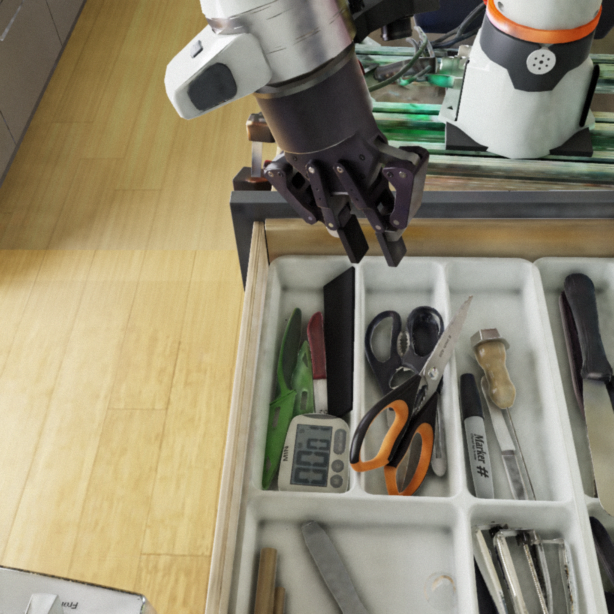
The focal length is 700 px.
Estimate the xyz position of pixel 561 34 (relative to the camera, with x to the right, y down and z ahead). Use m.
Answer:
(0.260, -0.278, 0.711)

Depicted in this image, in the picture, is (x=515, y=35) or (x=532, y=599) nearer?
(x=532, y=599)

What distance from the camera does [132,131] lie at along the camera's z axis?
220.1 cm

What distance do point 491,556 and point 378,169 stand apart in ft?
1.149

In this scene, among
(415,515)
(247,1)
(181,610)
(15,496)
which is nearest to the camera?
(247,1)

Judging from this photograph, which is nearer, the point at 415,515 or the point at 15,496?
the point at 415,515

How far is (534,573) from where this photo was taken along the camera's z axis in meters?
0.571

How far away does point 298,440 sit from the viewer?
0.664 meters

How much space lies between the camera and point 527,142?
31.99 inches

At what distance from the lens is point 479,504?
23.29 inches

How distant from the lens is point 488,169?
83.0 centimetres

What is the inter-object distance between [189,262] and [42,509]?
2.339ft

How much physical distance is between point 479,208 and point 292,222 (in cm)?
19.7

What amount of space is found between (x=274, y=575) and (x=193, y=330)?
1152 mm

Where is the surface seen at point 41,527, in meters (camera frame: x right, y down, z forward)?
(-0.540, 0.448, 1.414)

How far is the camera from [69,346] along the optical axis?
1.693m

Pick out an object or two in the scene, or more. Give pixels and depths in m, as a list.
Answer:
- wooden utensil (267, 601): 0.580 m
- long black slab (336, 298): 0.764 m
- black-handled utensils (599, 430): 0.635 m
- green knife (288, 346): 0.737 m
- red paring knife (318, 333): 0.753 m

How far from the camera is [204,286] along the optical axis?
179.1cm
